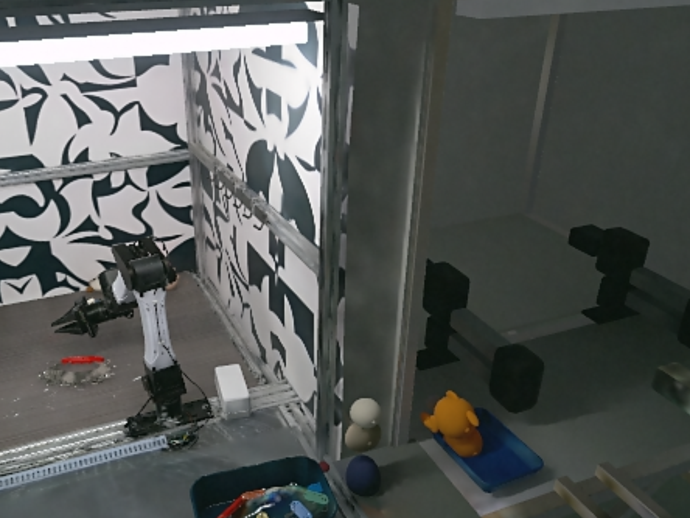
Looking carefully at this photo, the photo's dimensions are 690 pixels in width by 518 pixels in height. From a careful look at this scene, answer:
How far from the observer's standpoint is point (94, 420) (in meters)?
1.52

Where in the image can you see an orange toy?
(449, 409)

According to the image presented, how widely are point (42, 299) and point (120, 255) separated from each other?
0.81 meters

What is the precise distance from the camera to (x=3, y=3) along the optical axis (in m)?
0.83

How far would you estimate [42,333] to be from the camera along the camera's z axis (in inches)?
72.58

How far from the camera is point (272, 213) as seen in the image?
1.54 metres

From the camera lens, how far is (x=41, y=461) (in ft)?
4.52

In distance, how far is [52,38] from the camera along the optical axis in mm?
846

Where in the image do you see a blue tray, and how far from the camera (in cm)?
[505, 451], 150.3 cm

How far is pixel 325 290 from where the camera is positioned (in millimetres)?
1257

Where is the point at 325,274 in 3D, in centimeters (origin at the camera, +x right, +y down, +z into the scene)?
(-4.0, 3.0, 124.2)

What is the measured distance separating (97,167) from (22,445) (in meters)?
0.89

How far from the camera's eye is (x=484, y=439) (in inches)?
60.46

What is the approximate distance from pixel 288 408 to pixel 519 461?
21.51 inches

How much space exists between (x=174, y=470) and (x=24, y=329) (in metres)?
0.80

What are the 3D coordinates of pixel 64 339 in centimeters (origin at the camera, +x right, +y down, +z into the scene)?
(-81.4, 23.4, 182.0)
